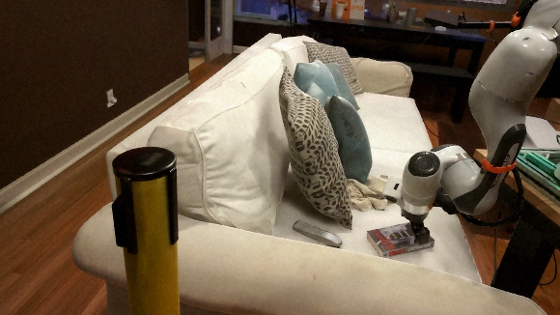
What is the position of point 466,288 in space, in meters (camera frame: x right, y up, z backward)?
(0.392, -0.274, -0.820)

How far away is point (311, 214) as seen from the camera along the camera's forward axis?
1.330m

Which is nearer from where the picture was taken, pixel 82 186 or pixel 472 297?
pixel 472 297

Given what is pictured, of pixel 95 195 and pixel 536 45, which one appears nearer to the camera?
pixel 536 45

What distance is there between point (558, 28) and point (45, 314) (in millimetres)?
1746

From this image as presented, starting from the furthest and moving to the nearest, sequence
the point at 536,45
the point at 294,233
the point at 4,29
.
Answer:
the point at 4,29
the point at 294,233
the point at 536,45

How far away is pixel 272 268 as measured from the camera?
0.825m

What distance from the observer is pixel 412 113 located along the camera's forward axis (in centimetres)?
235.3

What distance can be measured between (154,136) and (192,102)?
181mm

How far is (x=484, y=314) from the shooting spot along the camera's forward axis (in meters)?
0.772

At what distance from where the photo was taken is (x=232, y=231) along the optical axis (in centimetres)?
91.0

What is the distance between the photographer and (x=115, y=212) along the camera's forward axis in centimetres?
39.8

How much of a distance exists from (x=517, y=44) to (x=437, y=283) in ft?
1.604

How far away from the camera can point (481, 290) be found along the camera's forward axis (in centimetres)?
82.7

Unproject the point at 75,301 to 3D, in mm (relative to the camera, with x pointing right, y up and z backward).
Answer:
(-787, -556, -1498)

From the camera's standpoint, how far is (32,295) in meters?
1.509

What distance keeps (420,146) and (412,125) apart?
26.0 cm
